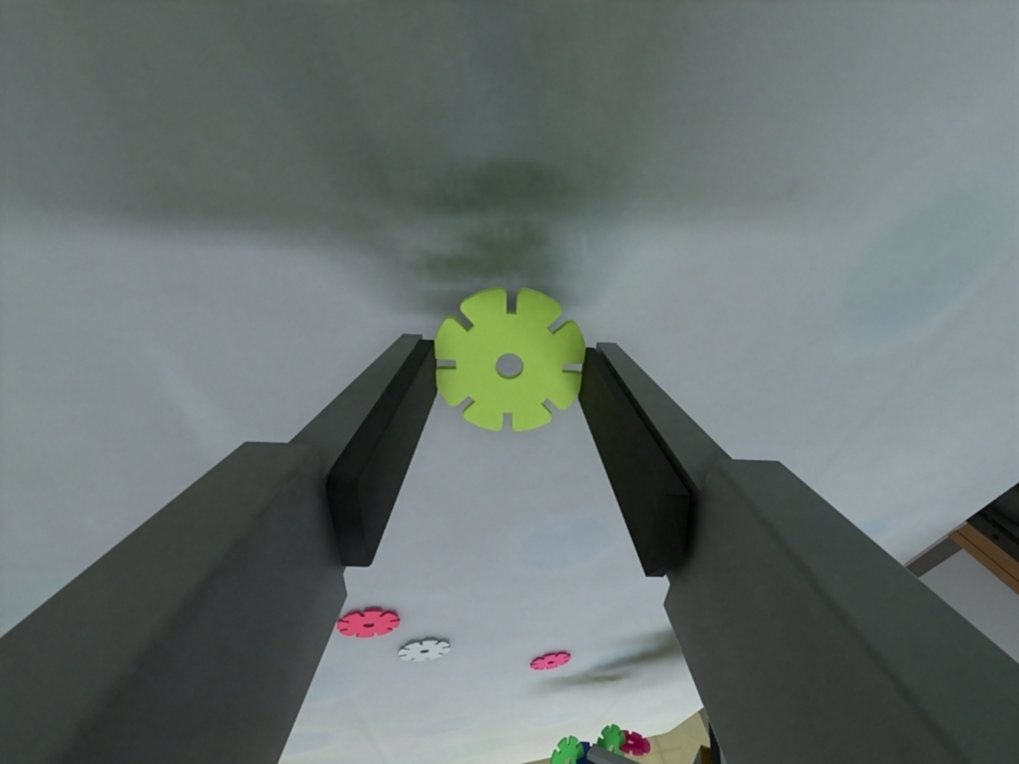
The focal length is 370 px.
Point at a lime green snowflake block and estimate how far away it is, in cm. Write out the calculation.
Position in the image: (544, 367)
Opposite edges: (435, 357), (583, 361)
Size in the image = √((583 - 435)² + (361 - 357)²) = 148 px
Physical size ≈ 3.1 cm
Depth = focal length × physical size / size in the image = 370 × 3.1 / 148 = 7.8 cm
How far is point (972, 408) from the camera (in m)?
0.171
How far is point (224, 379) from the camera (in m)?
0.103
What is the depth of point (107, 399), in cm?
10.1
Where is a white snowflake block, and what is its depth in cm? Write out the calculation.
Position in the image: (407, 651)
Opposite edges: (398, 654), (449, 644)
Size in the image = √((449 - 398)² + (654 - 644)²) = 52 px
Physical size ≈ 3.2 cm
Depth = focal length × physical size / size in the image = 370 × 3.2 / 52 = 22.8 cm
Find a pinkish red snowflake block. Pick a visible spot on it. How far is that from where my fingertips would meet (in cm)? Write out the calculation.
Where the fingertips would meet: at (508, 368), depth ≈ 7.9 cm
Pinkish red snowflake block: at (389, 617), depth ≈ 19.9 cm
Ahead = object depth - fingertip depth = 19.9 - 7.9 = 12.0 cm
Right of the fingertips ≈ -6.5 cm
Down from the fingertips ≈ 13.1 cm
Distance = √(ahead² + right² + down²) = √(12.0² + (-6.5)² + 13.1²) = 18.9 cm
